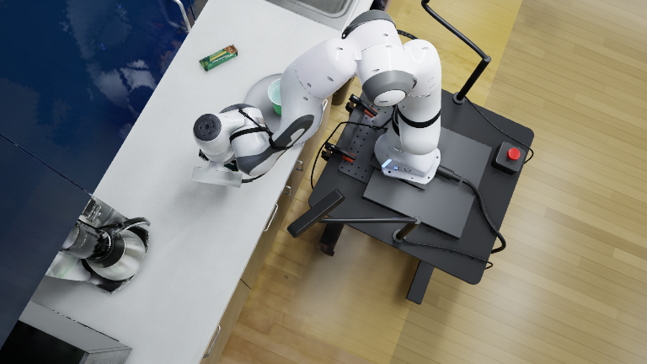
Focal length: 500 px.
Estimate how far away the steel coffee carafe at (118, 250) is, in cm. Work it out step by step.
Actual span ~ 20.0 cm
Edges: (105, 277), (137, 217)
Span in the image = sqrt((137 - 105)**2 + (277 - 217)**2) = 68 px
Depth = focal length * actual span / span in the image = 500 * 20.0 / 68 = 147.1 cm
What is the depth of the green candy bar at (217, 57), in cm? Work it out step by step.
Actual span ~ 13.3 cm
Edges: (202, 66), (237, 48)
Span in the image = sqrt((237 - 202)**2 + (66 - 48)**2) = 39 px
Depth = focal length * actual span / span in the image = 500 * 13.3 / 39 = 170.5 cm
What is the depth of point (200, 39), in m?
1.743
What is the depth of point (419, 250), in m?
1.662
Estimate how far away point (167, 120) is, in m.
1.653
